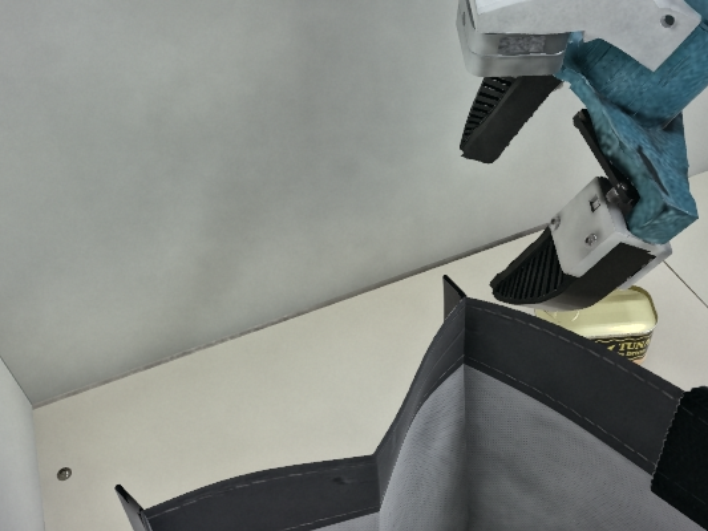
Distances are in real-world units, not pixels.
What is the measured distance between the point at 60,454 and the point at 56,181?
0.806ft

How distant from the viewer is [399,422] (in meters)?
0.223

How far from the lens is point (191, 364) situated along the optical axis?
77.1cm

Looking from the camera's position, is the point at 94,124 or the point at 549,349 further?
the point at 94,124

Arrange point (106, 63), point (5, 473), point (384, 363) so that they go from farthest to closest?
1. point (384, 363)
2. point (5, 473)
3. point (106, 63)

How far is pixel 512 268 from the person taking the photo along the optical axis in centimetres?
41.7

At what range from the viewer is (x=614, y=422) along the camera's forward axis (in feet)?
0.775

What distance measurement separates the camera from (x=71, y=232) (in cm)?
65.9

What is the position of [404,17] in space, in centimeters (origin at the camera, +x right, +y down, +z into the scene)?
(3.9, -19.2, 63.8)

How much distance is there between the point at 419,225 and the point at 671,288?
244 millimetres

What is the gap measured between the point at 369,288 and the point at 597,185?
0.467 meters

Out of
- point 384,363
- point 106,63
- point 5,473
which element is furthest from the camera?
point 384,363

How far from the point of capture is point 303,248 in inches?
29.76

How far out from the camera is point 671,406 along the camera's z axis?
8.67 inches

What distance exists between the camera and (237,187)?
0.686 m

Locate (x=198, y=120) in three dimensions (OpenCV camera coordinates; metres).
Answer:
(-0.118, -0.111, 0.633)

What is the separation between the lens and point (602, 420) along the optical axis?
0.239 meters

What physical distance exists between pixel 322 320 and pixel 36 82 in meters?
0.338

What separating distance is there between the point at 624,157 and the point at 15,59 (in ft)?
1.346

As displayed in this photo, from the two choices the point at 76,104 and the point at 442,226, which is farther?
the point at 442,226

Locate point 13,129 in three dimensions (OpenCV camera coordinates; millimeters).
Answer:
(-239, -96, 588)

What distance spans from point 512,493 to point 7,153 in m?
0.454

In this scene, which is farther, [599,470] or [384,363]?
[384,363]
